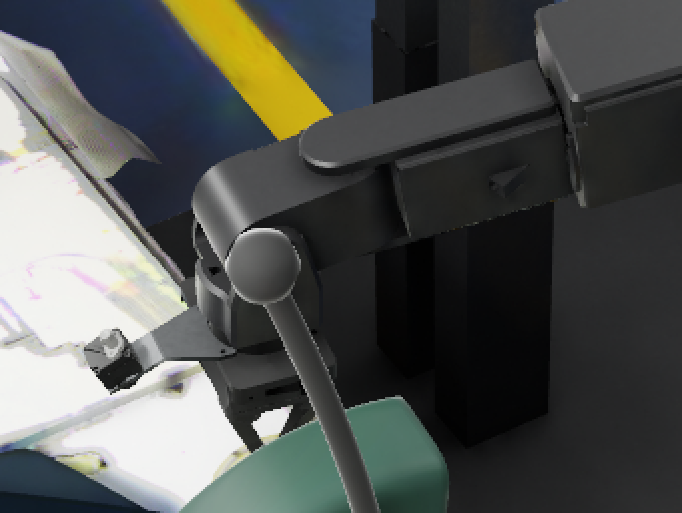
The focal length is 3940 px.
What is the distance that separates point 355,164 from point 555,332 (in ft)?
3.49

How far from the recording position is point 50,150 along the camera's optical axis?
2662mm

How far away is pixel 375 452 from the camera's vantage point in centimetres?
207.4

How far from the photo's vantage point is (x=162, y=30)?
4006mm

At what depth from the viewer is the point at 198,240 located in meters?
2.34

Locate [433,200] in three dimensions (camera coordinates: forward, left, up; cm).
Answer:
(229.7, -5.4, 3.3)

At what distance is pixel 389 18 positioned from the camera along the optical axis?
9.988 ft

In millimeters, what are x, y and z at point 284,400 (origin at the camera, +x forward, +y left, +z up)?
(2346, 34, -85)

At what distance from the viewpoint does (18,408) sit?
2.48 metres

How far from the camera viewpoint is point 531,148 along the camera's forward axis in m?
2.29

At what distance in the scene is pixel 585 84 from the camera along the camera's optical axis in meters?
2.25

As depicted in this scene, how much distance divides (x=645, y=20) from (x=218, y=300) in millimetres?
297

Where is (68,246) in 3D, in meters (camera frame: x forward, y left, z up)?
(2.591, 0.178, 0.007)

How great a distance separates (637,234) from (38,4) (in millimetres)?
884

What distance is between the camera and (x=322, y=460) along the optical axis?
6.805ft
